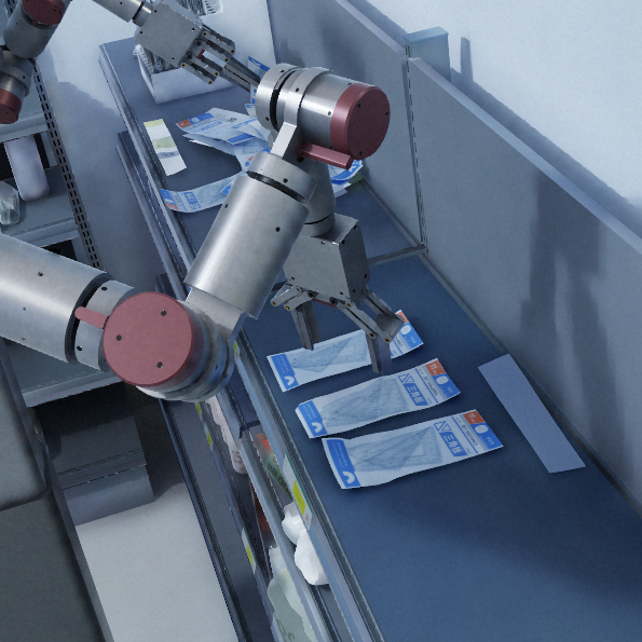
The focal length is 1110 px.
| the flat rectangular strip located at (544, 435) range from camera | 1.23m |
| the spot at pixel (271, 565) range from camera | 1.87m |
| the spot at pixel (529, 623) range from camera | 1.03m |
